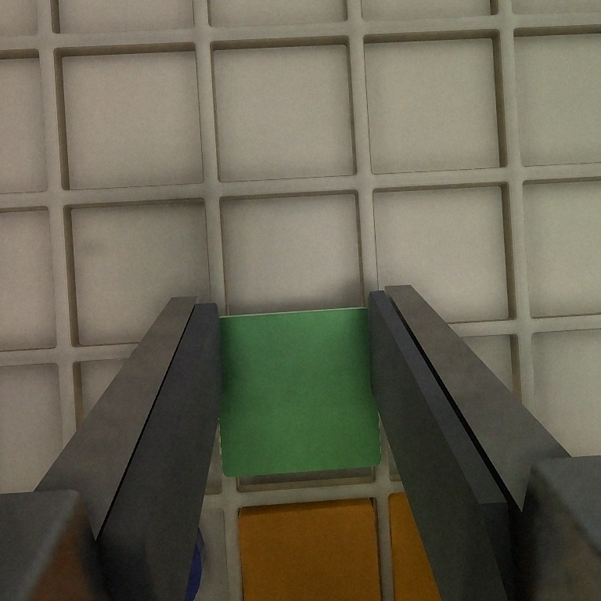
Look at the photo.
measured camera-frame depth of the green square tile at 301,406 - 72 millimetres.
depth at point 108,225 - 88 millimetres.
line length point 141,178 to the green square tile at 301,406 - 54 millimetres.
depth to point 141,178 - 89 millimetres.
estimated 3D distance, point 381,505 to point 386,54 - 88 millimetres.
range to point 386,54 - 90 millimetres.
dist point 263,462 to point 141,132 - 66 millimetres.
